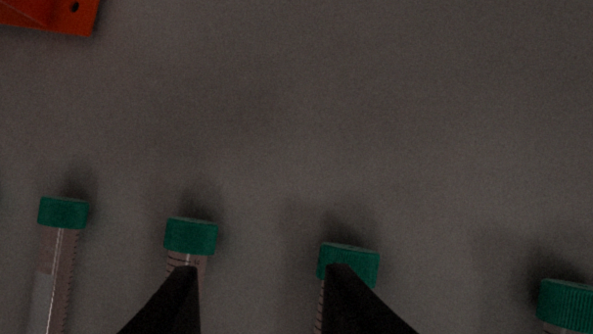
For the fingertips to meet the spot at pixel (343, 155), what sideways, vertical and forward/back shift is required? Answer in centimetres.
Roughly 3.6 cm right, 1.3 cm up and 7.4 cm forward.
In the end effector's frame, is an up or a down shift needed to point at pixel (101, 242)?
In gripper coordinates, the vertical direction toward pixel (101, 242) is down.
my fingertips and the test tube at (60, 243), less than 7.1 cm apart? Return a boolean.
false
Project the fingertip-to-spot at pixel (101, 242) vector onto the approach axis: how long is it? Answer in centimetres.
9.2 cm or so.
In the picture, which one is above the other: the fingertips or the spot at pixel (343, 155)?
The spot at pixel (343, 155) appears above the fingertips in the picture.
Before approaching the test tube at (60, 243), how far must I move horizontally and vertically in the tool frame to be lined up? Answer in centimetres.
Aligning the claw with the test tube at (60, 243) in the gripper frame takes 9.2 cm left and 3.3 cm down.
